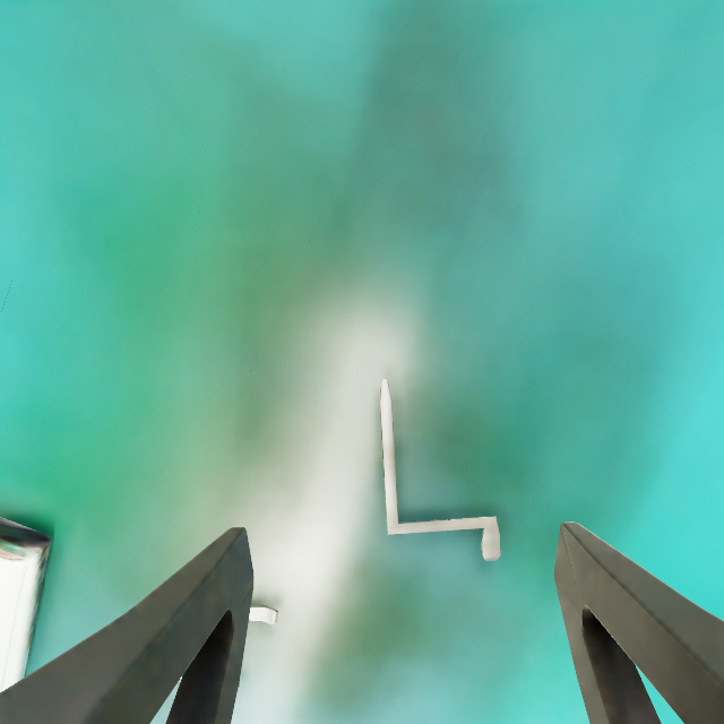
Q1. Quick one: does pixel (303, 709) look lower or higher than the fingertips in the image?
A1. lower

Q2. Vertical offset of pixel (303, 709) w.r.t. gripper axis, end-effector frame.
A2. down: 85 mm

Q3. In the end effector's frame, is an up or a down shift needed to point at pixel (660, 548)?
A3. down

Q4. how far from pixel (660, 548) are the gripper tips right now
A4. around 84 mm

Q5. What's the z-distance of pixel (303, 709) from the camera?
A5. around 164 mm

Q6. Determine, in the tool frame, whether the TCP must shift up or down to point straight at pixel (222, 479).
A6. down

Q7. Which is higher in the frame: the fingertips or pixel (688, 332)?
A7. pixel (688, 332)

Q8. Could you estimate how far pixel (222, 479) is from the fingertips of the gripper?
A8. around 61 mm

